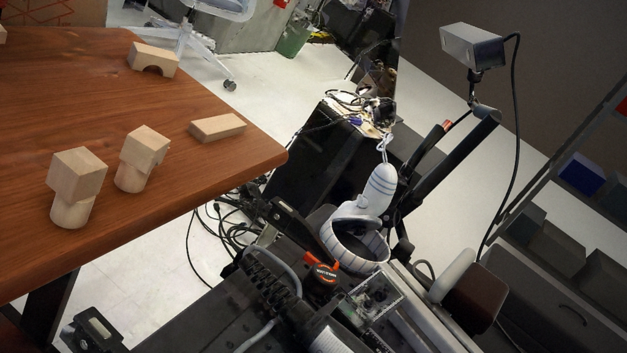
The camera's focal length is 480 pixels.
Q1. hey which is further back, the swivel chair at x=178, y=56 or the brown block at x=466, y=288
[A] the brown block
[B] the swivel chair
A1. B

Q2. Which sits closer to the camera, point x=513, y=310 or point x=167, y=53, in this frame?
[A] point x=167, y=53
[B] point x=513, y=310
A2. A

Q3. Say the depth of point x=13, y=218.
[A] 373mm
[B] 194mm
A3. A

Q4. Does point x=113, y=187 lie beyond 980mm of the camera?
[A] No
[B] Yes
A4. A

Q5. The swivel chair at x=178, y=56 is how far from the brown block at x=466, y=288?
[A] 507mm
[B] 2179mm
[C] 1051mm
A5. B

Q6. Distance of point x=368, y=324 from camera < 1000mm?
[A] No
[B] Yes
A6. B

